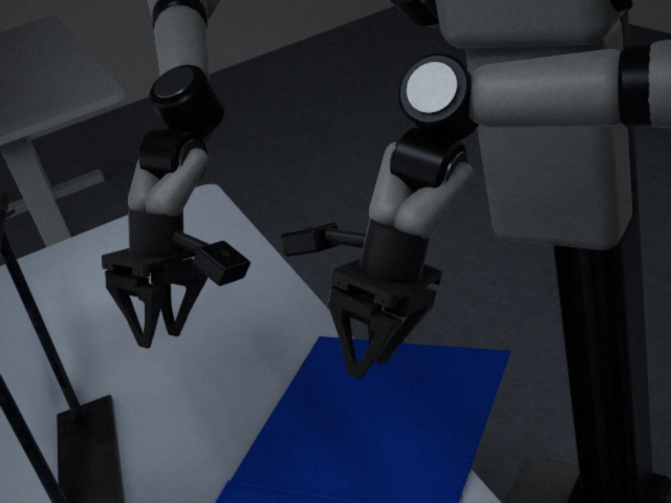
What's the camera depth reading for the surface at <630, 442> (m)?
1.390 m.
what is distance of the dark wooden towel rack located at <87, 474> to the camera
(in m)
1.152 m.
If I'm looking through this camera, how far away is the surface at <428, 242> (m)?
0.746 m.
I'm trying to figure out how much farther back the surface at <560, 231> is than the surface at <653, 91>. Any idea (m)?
0.436 m.
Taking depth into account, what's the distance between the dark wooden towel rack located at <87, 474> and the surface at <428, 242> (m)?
0.662 m.
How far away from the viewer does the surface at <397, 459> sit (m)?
1.054 m.
